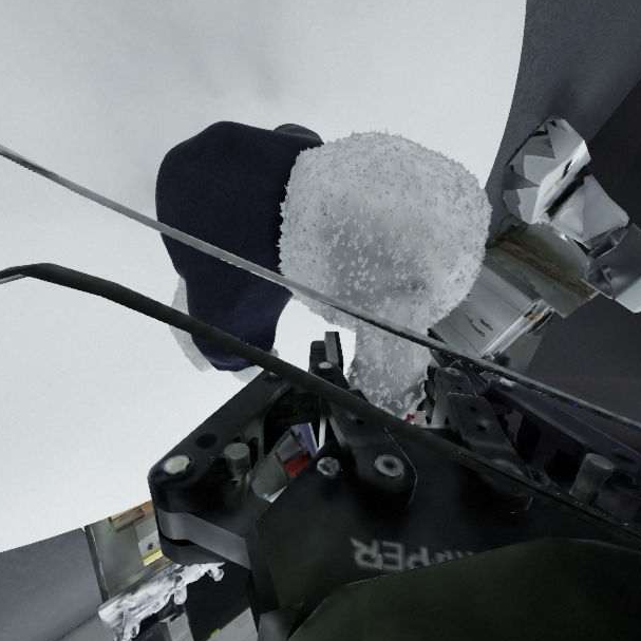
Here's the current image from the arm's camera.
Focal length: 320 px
Q1. Which is the far one, the spot at pixel (198, 467) or the spot at pixel (3, 252)? Answer in JSON.
A1. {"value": "spot at pixel (3, 252)"}

Q2. What is the depth value of the spot at pixel (452, 515)? In mm, please. Answer in JSON.
A2. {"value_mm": 68}

Q3. Camera distance of the spot at pixel (104, 152)? In mm, please. Answer in JSON.
A3. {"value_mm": 264}

Q4. Compared with the spot at pixel (364, 526), is the spot at pixel (400, 69) closer to the camera? Answer in JSON.
A4. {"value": false}

Q5. How far do you reckon the spot at pixel (452, 515) is from the spot at pixel (3, 252)? In mm, please. Answer in JSON.
A5. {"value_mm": 369}

Q6. Range to the spot at pixel (282, 519)? In mm, please. Answer in JSON.
A6. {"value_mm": 66}

